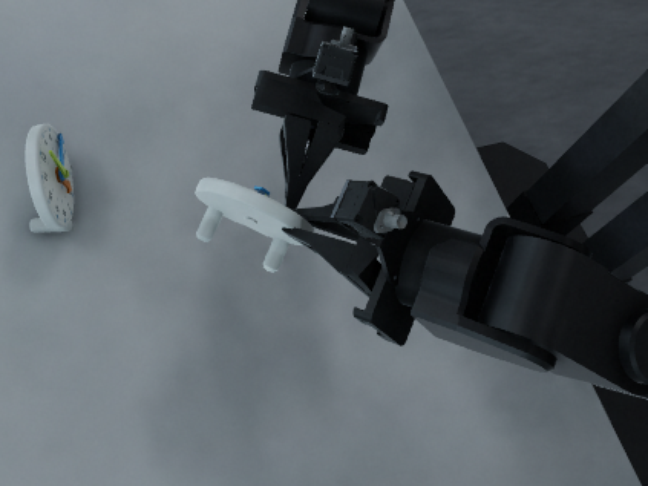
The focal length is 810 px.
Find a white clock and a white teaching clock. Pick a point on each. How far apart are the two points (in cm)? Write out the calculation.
White clock: at (57, 178), depth: about 71.0 cm
White teaching clock: at (225, 193), depth: about 56.6 cm
Difference in the image plane: about 15.3 cm
Depth difference = 71.0 - 56.6 = 14.4 cm
Straight-line distance = sqrt(difference in the image plane^2 + depth difference^2) = sqrt(15.3^2 + 14.4^2) = 21.0 cm
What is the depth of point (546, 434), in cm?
72.3
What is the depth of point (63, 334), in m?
0.69
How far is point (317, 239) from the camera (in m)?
0.54
